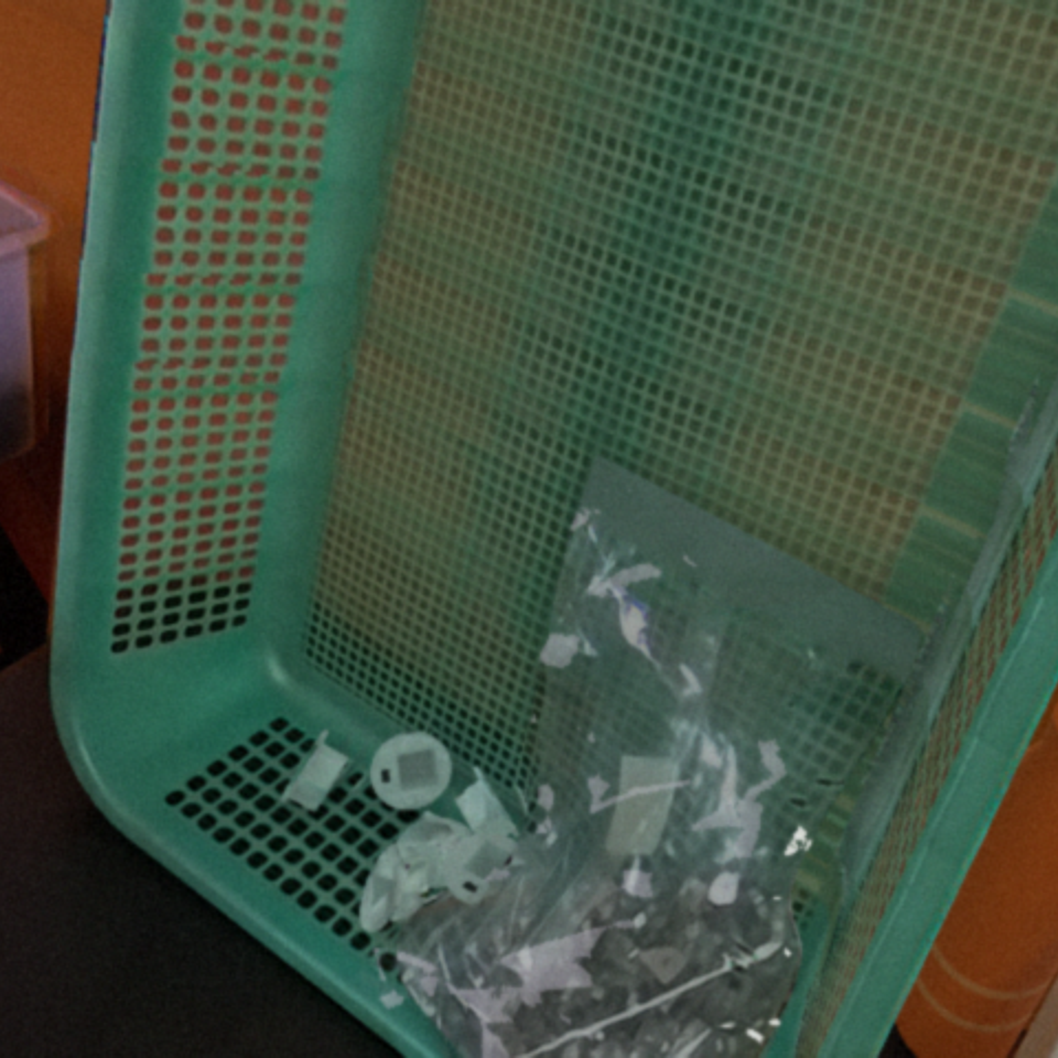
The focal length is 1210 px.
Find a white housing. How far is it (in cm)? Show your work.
Position in the image: (422, 772)
Edge pixels: (370, 770), (451, 770)
Size in the image = 451 - 370 = 81 px
True size ≈ 3.6 cm
Distance from the camera = focal length · true size / size in the image = 1210 · 3.6 / 81 = 53.8 cm
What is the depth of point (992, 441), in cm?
41.9
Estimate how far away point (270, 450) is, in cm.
55.3
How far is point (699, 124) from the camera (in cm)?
44.6
